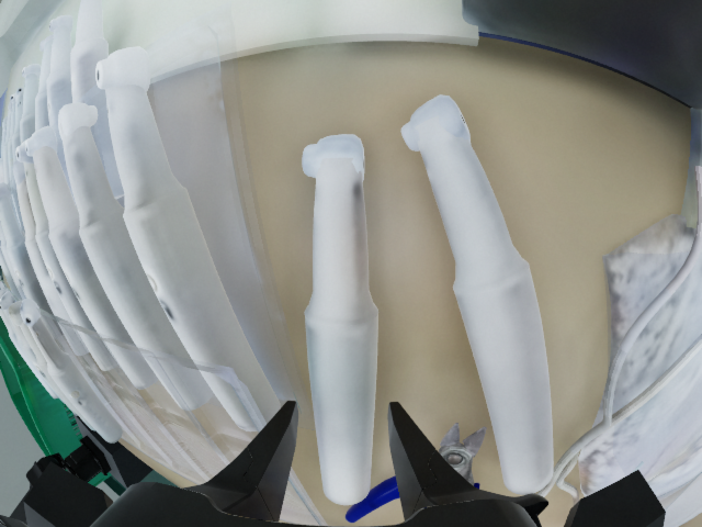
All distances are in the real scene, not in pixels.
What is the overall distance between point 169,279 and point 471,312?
0.384ft

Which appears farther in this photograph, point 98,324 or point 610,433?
point 98,324

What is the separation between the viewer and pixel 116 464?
1.126ft

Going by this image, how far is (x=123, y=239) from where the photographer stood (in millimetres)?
126

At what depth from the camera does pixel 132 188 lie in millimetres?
96

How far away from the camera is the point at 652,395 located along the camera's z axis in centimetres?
8.5

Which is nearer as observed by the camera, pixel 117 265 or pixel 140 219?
pixel 140 219

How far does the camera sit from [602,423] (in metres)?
0.100

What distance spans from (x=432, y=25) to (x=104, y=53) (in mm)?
220

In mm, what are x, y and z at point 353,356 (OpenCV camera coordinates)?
(1, 37, 116)

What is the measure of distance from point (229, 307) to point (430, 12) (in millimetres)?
159

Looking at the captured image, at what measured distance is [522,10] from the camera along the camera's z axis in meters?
0.070

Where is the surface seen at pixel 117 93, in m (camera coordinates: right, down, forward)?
(-0.095, -0.069, 0.084)

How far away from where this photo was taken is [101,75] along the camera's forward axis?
7.5 centimetres

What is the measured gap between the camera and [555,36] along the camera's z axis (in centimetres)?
7.8

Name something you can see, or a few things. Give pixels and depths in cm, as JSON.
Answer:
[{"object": "white cylindrical handle", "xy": [341, 457], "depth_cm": 13.0}, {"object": "white cord", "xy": [642, 320], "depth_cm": 8.7}]

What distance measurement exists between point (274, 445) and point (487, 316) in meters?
0.088

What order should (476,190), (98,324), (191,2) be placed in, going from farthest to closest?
(98,324) → (191,2) → (476,190)
